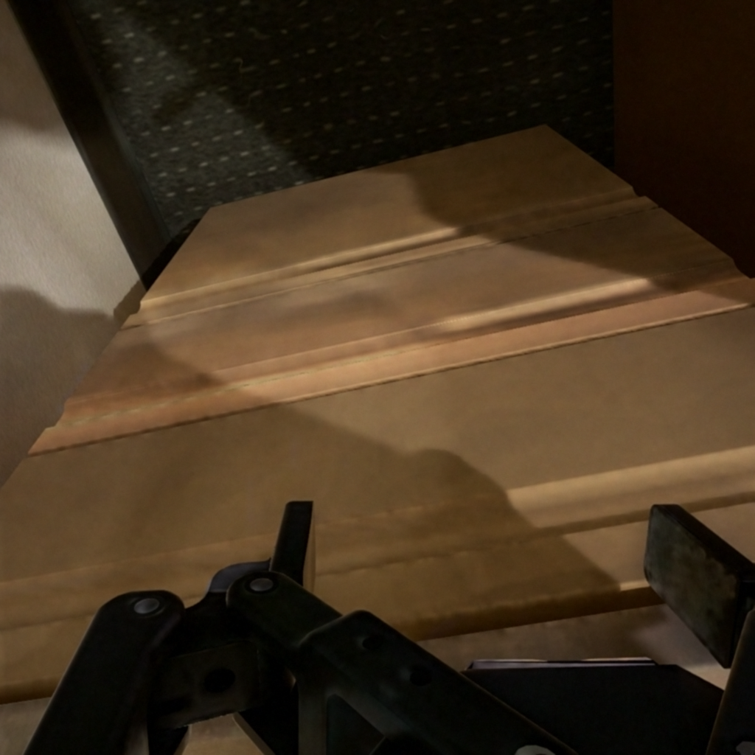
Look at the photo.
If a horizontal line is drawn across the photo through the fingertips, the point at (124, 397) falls above it.
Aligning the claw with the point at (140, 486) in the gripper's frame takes 5.1 inches to the left and 1.3 inches down.
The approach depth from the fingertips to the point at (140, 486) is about 4.0 inches.
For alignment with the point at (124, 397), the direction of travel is left.
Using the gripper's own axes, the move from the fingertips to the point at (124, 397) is 6.7 inches to the left, 0.6 inches down and 7.5 inches forward.
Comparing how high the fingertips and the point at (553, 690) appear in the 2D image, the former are higher.
